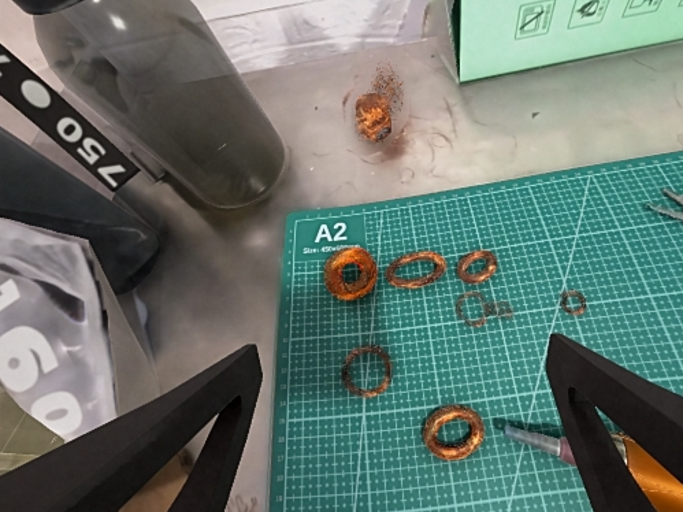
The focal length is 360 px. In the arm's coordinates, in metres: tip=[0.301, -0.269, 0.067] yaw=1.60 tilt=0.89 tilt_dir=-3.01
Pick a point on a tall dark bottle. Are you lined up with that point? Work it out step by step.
Tall dark bottle: at (91, 36)
Going straight down, the gripper lands at: (433, 388)
Gap right in the image ≈ -0.174 m
Gap up in the image ≈ 0.176 m
Image right, in the arm's axes = (cos(yaw), sin(yaw)) = (cos(1.60), sin(1.60)) = (-0.029, 1.000)
Image up, in the arm's axes = (-sin(yaw), cos(yaw)) = (-1.000, -0.029)
Move = gap right × image right + gap up × image up = -0.174 × (-0.029, 1.000) + 0.176 × (-1.000, -0.029) = (-0.171, -0.179) m
New position = tip + move = (0.301, -0.269) + (-0.171, -0.179) = (0.130, -0.448) m
Length of the move = √((-0.171)² + (-0.179)²) = 0.248 m
Lined up (within 0.02 m)? 0.248 ≥ 0.02, so no
